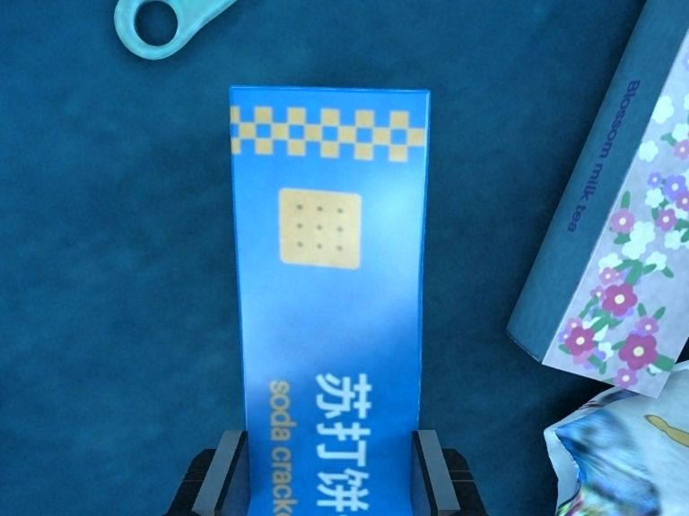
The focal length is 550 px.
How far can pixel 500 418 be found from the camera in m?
0.291

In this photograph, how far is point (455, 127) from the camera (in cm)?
25.6

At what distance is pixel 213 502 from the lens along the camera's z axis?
0.125m

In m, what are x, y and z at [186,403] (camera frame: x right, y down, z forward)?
(-0.079, 0.073, 0.276)

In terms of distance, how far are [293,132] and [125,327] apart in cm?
17.0

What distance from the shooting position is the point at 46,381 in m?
0.268

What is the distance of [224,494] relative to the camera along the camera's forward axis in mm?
127

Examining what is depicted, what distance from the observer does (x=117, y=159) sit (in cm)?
24.8

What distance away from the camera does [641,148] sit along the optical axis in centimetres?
22.3

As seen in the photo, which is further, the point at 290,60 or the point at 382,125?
the point at 290,60

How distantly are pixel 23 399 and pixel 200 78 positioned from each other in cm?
17.7

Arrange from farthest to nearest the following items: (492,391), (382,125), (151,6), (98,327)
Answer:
1. (492,391)
2. (98,327)
3. (151,6)
4. (382,125)

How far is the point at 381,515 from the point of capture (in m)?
0.161

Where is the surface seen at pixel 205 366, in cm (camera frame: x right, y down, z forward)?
(-6.8, 5.4, 27.2)

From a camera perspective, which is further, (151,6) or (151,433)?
(151,433)

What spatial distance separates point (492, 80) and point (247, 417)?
0.186 m

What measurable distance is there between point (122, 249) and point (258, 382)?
137mm
